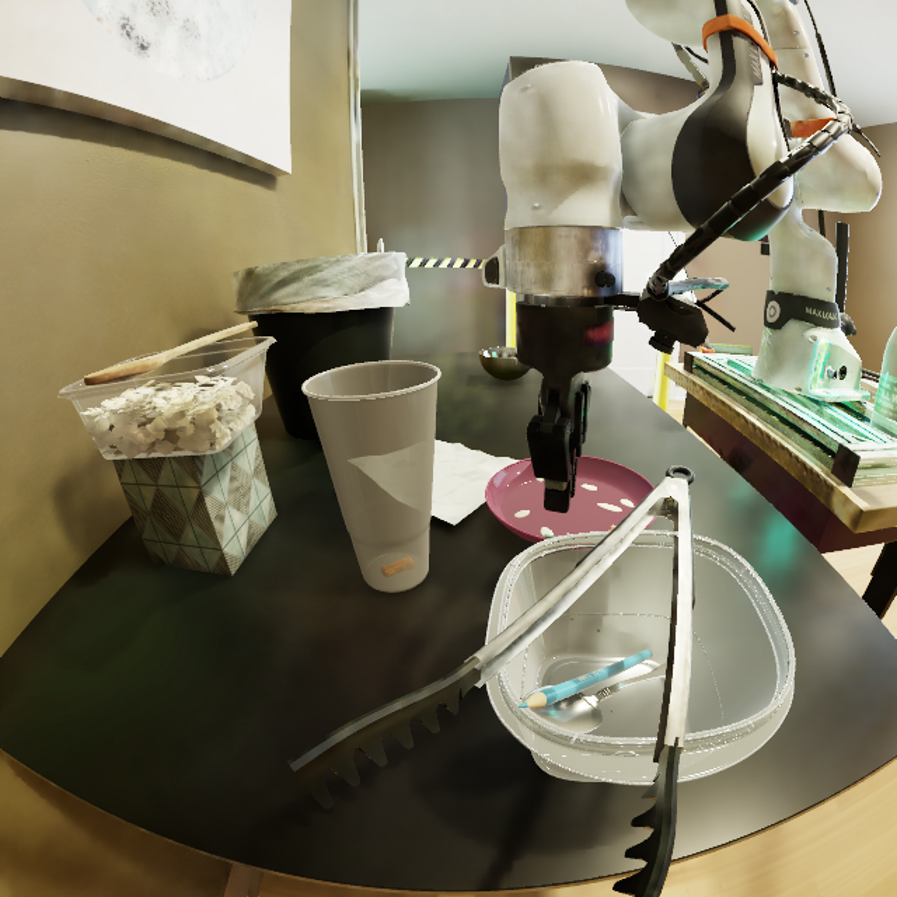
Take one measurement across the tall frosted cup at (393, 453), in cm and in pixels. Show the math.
Physical size ≈ 16.8 cm
Edges: (365, 363), (428, 559)
Apparent size = √((428 - 365)² + (559 - 363)²) = 206 px
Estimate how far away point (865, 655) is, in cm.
20.9
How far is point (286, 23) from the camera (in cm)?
67.5
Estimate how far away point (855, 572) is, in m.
1.115
